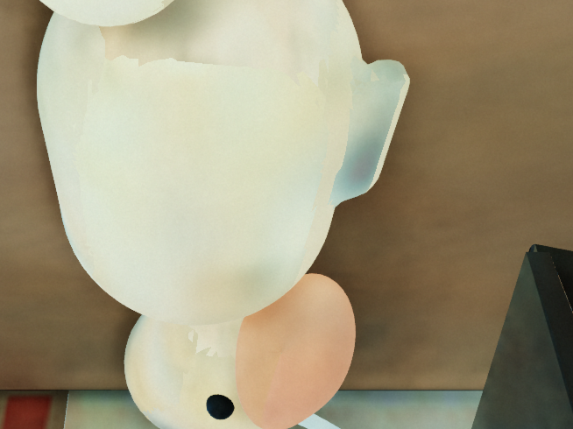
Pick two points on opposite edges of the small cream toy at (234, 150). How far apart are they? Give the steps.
Actual size ≈ 3.1 cm
Opposite edges: (55, 184), (397, 120)
Size in pixels = √((397 − 55)² + (184 − 120)²) = 348 px
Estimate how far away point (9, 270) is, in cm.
14.5
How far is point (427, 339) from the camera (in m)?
0.154
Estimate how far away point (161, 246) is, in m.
0.101
